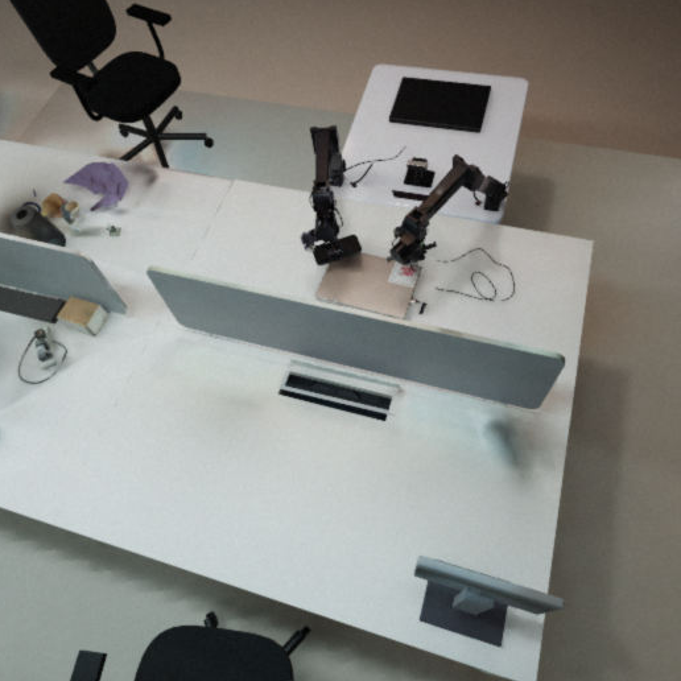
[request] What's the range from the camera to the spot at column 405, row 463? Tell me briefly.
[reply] I'd say 159 cm.
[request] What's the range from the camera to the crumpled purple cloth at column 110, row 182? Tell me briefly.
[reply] I'd say 228 cm.
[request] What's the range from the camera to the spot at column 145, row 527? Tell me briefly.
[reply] I'd say 156 cm.
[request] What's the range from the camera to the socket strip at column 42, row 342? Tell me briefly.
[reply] I'd say 185 cm.
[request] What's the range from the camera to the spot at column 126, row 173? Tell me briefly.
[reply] I'd say 232 cm.
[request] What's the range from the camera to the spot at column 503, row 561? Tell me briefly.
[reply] I'd say 144 cm.
